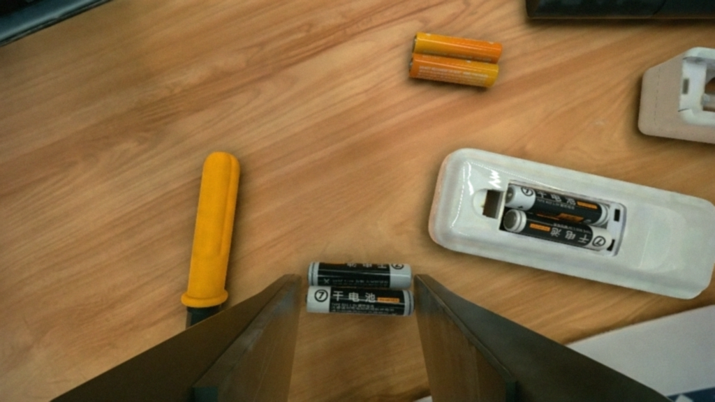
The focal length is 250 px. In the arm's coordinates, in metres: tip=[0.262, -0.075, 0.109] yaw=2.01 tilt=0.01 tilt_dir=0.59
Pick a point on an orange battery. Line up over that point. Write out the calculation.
Orange battery: at (482, 51)
Spot straight below the gripper: (359, 287)
Gap right in the picture ≈ 0.060 m
Gap up in the picture ≈ 0.120 m
Picture right, in the arm's axes = (cos(yaw), sin(yaw)) = (cos(2.01), sin(2.01)) = (-0.425, 0.905)
Picture up, in the arm's axes = (-sin(yaw), cos(yaw)) = (-0.905, -0.425)
Move = gap right * picture right + gap up * picture up = 0.060 * (-0.425, 0.905) + 0.120 * (-0.905, -0.425) = (-0.134, 0.003) m
Target = tip + move = (0.262, -0.075) + (-0.134, 0.003) = (0.128, -0.072) m
Length of the move = sqrt((-0.134)^2 + 0.003^2) = 0.134 m
Already lined up (within 0.02 m)? 0.134 >= 0.02, so no
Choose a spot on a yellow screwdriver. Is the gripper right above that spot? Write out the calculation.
Yellow screwdriver: at (210, 298)
Spot straight below the gripper: (359, 287)
Gap right in the picture ≈ -0.070 m
Gap up in the picture ≈ 0.000 m
Picture right, in the arm's axes = (cos(yaw), sin(yaw)) = (cos(2.01), sin(2.01)) = (-0.425, 0.905)
Picture up, in the arm's axes = (-sin(yaw), cos(yaw)) = (-0.905, -0.425)
Move = gap right * picture right + gap up * picture up = -0.070 * (-0.425, 0.905) + 0.000 * (-0.905, -0.425) = (0.030, -0.063) m
Target = tip + move = (0.262, -0.075) + (0.030, -0.063) = (0.292, -0.138) m
Length of the move = sqrt(0.030^2 + (-0.063)^2) = 0.070 m
Lined up (within 0.02 m)? 0.070 >= 0.02, so no
